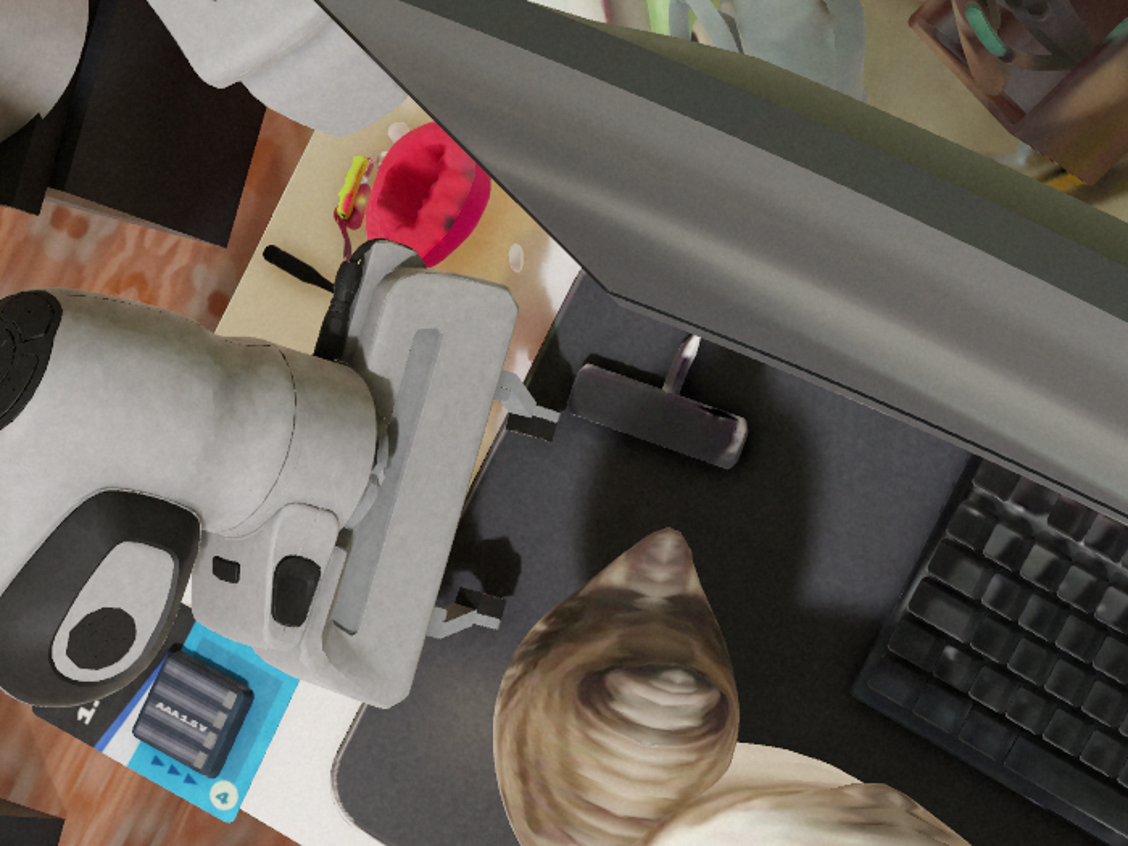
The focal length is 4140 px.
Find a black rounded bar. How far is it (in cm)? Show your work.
Position in the image: (696, 431)
Endpoints: (649, 441), (683, 343)
Apparent size = √((683 - 649)² + (441 - 343)²) = 104 px
Actual size ≈ 4.8 cm
Depth = focal length · actual size / apparent size = 4140 · 4.8 / 104 = 191.1 cm
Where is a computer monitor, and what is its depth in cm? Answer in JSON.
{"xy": [969, 295], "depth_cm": 141.9}
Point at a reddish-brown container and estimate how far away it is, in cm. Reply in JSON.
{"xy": [1086, 92], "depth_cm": 177.8}
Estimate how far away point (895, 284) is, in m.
1.475
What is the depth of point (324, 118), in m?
1.628
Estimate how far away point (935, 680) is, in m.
1.852
